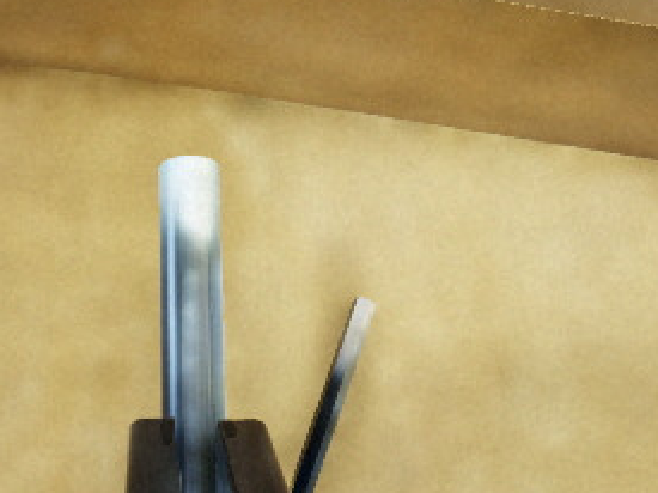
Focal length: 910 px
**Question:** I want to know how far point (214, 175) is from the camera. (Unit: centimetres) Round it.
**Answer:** Estimated at 15 cm.

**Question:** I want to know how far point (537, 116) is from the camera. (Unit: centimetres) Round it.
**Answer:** Estimated at 24 cm.

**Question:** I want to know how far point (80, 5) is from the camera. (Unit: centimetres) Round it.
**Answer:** Estimated at 20 cm.

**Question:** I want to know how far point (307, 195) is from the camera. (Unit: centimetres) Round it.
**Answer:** Estimated at 23 cm.

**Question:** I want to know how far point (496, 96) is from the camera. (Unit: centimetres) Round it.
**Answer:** Estimated at 23 cm.

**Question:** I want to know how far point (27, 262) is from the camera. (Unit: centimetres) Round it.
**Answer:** Estimated at 21 cm.

